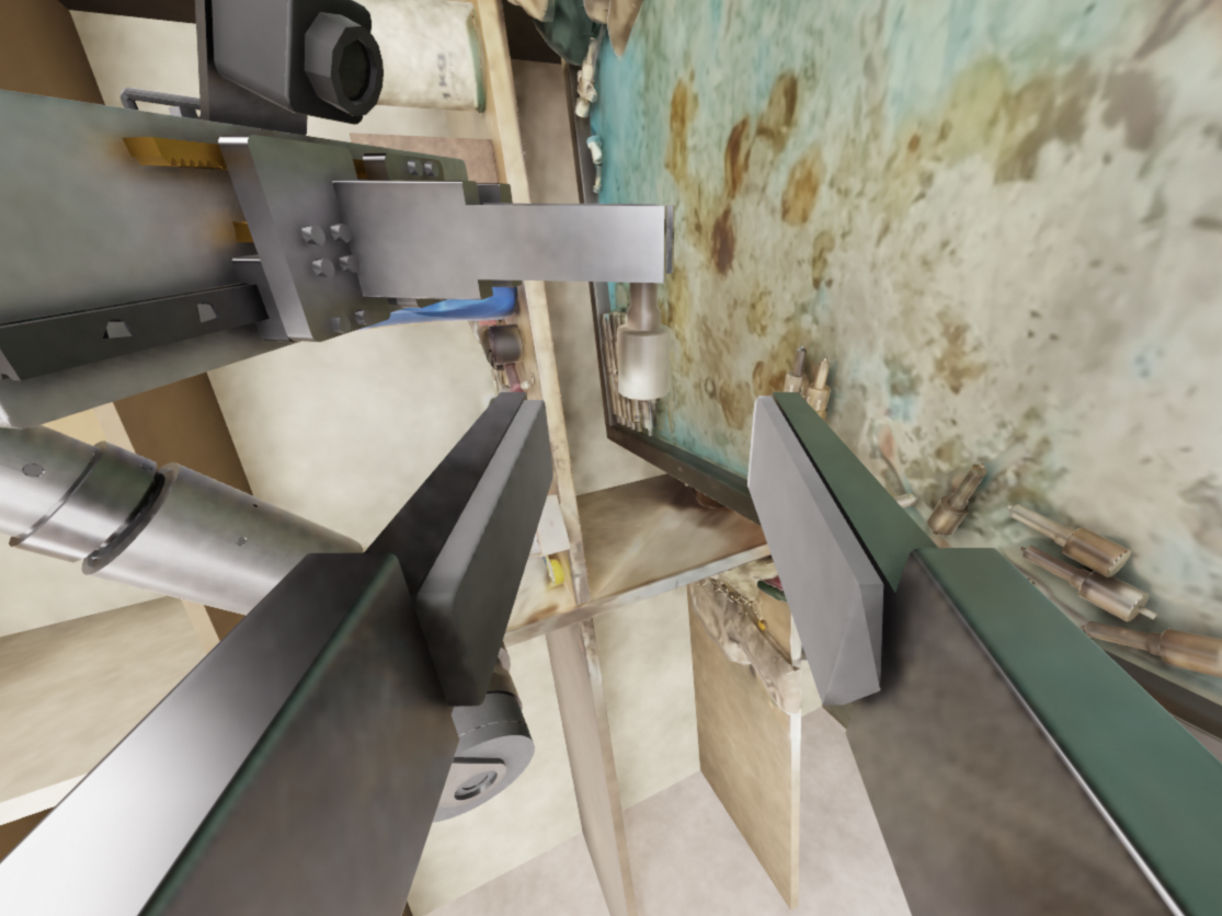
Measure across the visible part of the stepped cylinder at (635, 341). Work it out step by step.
Actual size ≈ 1.3 cm
Edges: (617, 341), (670, 341)
Size in the image = 670 - 617 = 53 px
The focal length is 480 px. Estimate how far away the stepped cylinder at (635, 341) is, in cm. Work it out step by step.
Depth = focal length × actual size / size in the image = 480 × 1.3 / 53 = 11.8 cm
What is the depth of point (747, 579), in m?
0.99
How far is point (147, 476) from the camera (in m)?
0.22
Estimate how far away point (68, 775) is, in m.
0.52
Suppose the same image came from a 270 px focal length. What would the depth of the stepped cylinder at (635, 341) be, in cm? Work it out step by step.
Depth = focal length × actual size / size in the image = 270 × 1.3 / 53 = 6.6 cm
